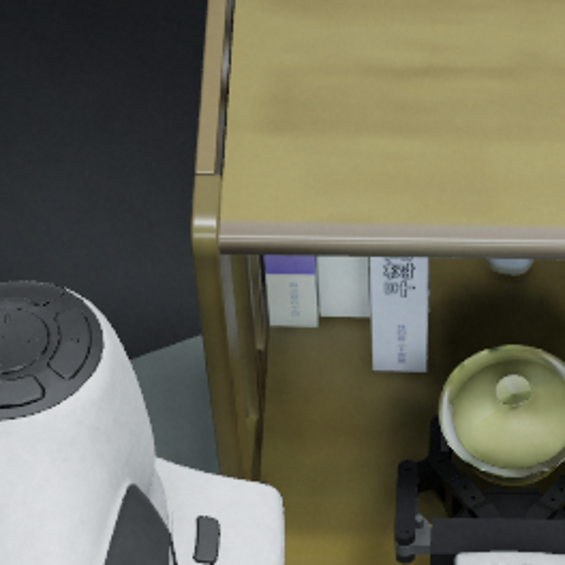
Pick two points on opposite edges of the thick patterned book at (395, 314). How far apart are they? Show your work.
True size ≈ 3.6 cm
Edges: (370, 314), (428, 314)
Size in the image = 428 - 370 = 58 px
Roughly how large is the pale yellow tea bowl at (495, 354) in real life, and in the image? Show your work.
True size ≈ 8.8 cm
Edges: (464, 361), (562, 460)
Size in the image = sqrt((562 - 464)^2 + (460 - 361)^2) = 139 px
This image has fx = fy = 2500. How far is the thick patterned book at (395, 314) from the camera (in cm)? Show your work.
Depth = focal length * true size / size in the image = 2500 * 3.6 / 58 = 155.2 cm
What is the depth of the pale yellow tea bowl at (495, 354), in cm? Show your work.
Depth = focal length * true size / size in the image = 2500 * 8.8 / 139 = 158.3 cm
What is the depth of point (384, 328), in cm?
155.9
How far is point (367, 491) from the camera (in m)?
1.56
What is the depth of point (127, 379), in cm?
90.2
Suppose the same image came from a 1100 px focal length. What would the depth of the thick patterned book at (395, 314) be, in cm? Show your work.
Depth = focal length * true size / size in the image = 1100 * 3.6 / 58 = 68.3 cm
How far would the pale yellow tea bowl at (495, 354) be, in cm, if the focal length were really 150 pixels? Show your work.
Depth = focal length * true size / size in the image = 150 * 8.8 / 139 = 9.5 cm
